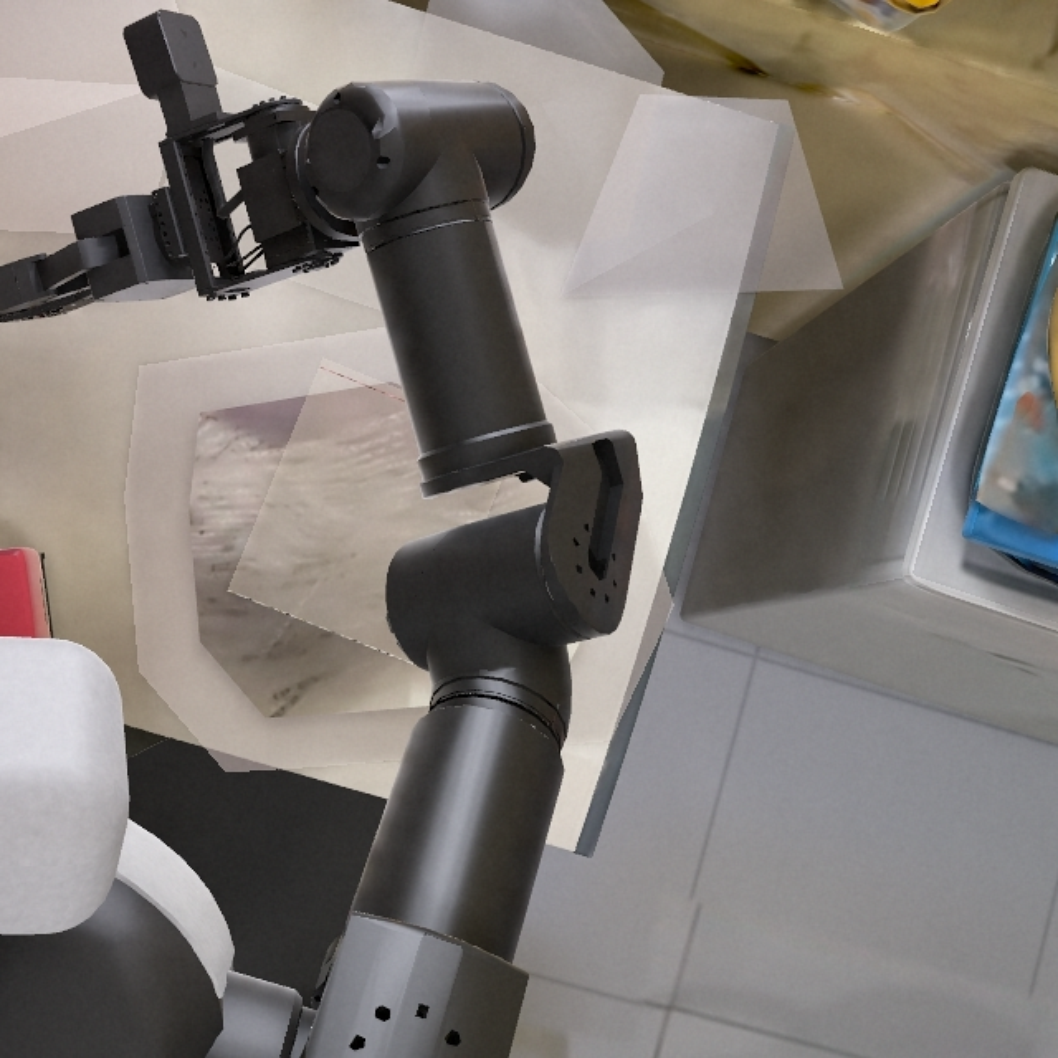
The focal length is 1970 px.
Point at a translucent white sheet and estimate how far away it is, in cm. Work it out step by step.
Location: (688, 212)
Edges: (695, 96), (700, 292)
Span in pixels = √((700 − 695)² + (292 − 96)²) = 196 px
Actual span ≈ 14.1 cm
Distance = focal length × actual span ÷ span in pixels = 1970 × 14.1 ÷ 196 = 141.7 cm
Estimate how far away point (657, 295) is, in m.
1.394
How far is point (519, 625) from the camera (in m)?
1.040
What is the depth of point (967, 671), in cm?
186.8
